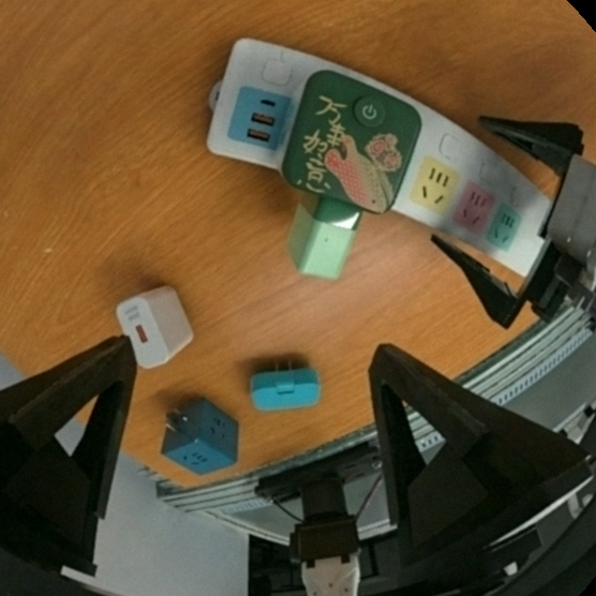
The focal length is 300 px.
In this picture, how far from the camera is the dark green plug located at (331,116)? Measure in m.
It's roughly 0.111 m from the lens.

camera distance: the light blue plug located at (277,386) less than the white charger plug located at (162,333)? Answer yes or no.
No.

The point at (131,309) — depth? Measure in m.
Maybe 0.184 m.

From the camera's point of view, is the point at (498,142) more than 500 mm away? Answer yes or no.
No.

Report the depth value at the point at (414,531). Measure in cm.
Estimated at 6.5 cm.

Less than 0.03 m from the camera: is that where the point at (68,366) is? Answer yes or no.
No.

